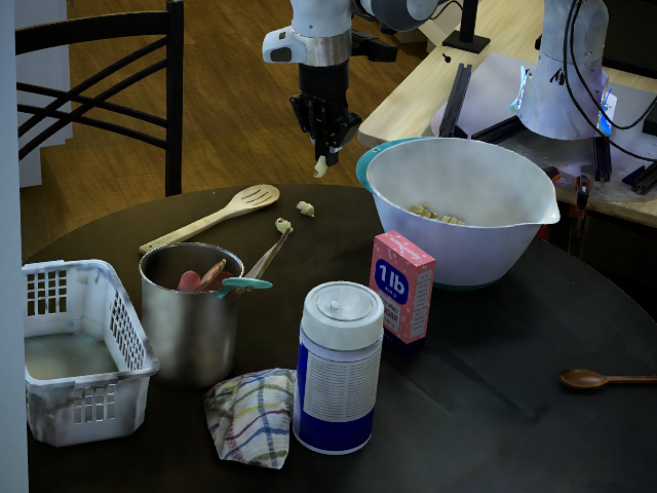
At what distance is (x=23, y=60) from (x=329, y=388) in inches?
83.18

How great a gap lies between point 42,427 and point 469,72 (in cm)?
129.0

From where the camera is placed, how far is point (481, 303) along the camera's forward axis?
7.982ft

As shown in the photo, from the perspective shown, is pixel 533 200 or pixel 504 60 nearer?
pixel 533 200

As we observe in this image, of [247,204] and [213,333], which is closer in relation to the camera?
[213,333]

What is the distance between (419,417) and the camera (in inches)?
85.66

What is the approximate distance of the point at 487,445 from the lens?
7.005 feet

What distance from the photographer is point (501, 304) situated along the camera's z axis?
2435 millimetres

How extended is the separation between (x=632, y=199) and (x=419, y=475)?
0.844 meters

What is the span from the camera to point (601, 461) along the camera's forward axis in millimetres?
2124

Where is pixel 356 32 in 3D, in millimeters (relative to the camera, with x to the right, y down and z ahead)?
(43, -322, 2359)

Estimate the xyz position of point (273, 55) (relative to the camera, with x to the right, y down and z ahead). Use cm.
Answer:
(-8.0, -27.7, 227.5)

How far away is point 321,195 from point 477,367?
0.525 meters

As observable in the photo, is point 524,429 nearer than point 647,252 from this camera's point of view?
Yes

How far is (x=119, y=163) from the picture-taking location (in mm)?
4275

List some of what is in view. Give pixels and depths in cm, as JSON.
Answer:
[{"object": "white checkered cloth", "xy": [241, 432], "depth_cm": 207.5}, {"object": "white plastic basket", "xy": [83, 389], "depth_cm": 202.3}, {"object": "wooden spatula", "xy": [246, 204], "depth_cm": 261.7}, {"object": "white mixing bowl", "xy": [473, 194], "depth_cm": 256.5}]

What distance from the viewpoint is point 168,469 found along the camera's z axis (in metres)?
2.040

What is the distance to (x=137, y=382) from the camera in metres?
2.047
